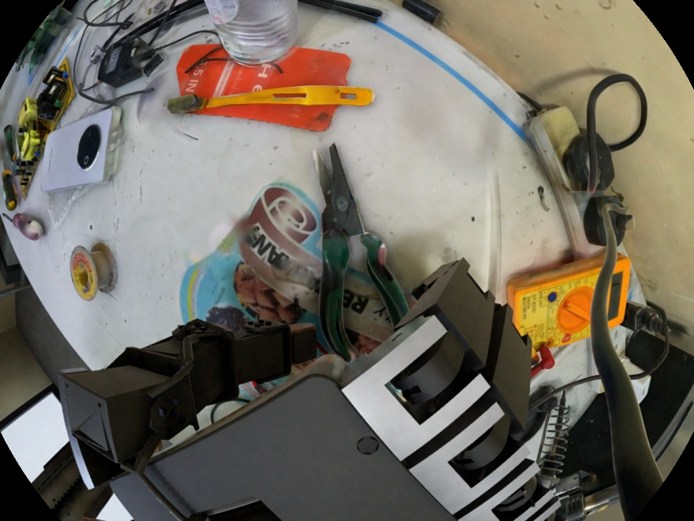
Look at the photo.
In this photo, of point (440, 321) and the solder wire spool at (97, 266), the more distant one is the solder wire spool at (97, 266).
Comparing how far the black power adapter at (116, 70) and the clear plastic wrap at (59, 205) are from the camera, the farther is the clear plastic wrap.
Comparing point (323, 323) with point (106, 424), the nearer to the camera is point (106, 424).
